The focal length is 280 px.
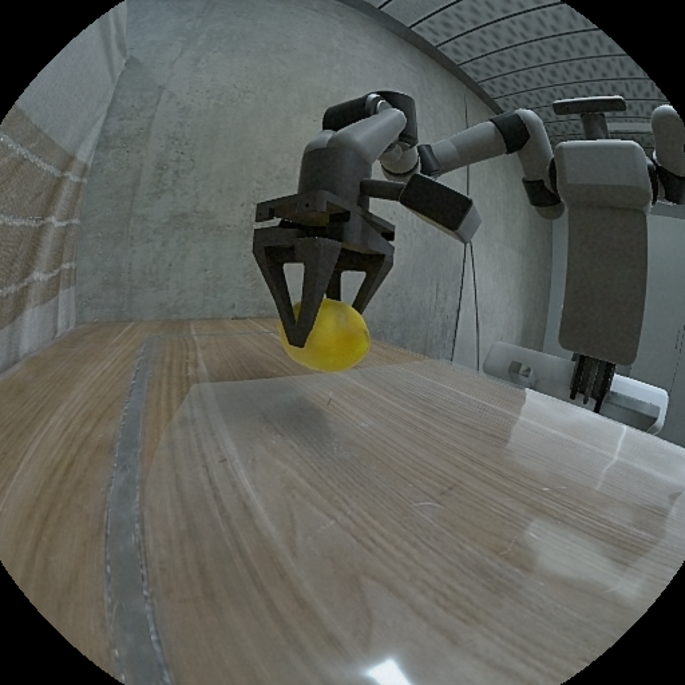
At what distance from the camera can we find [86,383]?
23.3 cm

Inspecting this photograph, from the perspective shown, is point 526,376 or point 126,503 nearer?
point 126,503

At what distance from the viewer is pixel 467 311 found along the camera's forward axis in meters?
1.411

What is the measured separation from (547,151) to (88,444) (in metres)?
0.794

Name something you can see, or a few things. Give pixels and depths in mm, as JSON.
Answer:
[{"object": "yellow lemon", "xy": [335, 321], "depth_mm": 189}]

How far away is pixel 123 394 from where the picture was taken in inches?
9.13

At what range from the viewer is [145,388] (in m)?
0.255

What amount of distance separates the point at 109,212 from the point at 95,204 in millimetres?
55

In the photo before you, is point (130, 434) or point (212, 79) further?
point (212, 79)

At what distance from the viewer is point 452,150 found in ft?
1.389

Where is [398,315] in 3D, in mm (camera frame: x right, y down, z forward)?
(229, -113, 1135)

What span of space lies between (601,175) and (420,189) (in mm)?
467

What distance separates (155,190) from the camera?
1.896ft

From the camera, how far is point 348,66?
75.3 cm

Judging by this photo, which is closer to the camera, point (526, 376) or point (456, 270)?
point (526, 376)

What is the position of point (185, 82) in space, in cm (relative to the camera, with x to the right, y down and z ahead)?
(-49.3, -81.6, 50.2)

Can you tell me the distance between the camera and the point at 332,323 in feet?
0.620

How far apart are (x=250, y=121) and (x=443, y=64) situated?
130.8 centimetres
